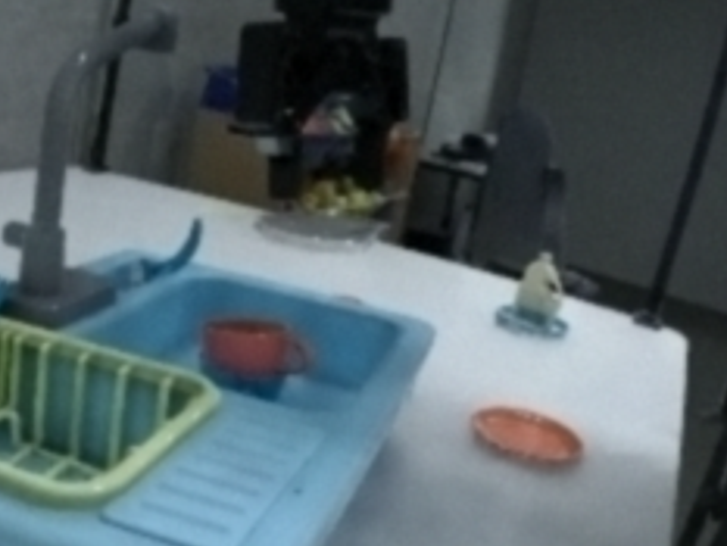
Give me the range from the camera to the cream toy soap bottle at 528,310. Estimated at 0.999 m.
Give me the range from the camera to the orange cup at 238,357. Estimated at 0.475 m.
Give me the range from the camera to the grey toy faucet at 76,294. Estimated at 0.462 m.
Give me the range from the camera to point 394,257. Estimated at 1.259 m.
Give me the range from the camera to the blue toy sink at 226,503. Estimated at 0.294 m.
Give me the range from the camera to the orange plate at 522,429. Estimated at 0.677 m.
